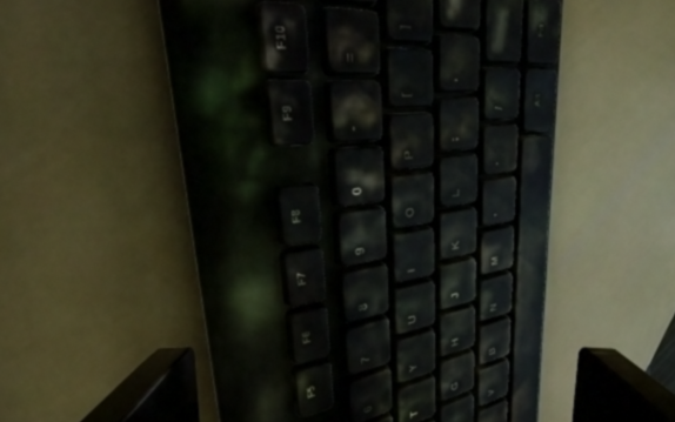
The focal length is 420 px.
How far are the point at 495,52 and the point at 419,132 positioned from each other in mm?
40

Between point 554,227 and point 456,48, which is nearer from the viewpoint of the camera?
point 456,48

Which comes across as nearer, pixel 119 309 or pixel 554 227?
pixel 119 309

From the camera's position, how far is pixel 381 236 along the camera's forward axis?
0.13 meters

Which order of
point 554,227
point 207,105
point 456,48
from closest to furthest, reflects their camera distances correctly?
point 207,105
point 456,48
point 554,227

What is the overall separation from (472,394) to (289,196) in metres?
0.11

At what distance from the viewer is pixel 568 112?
18.9cm

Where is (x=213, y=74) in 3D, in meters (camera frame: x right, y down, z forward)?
(-0.031, -0.034, 0.110)

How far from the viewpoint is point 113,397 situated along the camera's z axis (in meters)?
0.07

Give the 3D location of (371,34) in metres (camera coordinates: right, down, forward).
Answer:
(0.010, -0.050, 0.122)

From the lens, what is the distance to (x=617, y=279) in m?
0.22

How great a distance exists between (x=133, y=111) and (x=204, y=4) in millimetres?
42

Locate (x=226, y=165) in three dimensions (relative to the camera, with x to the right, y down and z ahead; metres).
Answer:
(-0.029, -0.012, 0.114)

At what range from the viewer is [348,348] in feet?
0.44

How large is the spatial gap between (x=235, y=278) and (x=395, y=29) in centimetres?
8.6

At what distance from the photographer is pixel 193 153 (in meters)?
0.11

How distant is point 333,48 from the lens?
0.12 m

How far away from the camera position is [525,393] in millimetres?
175

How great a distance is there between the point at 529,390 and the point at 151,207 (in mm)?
169

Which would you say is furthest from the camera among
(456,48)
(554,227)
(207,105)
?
(554,227)

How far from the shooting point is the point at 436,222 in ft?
0.47

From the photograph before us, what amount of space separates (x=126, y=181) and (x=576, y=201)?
194 millimetres

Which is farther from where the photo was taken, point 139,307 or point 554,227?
point 554,227
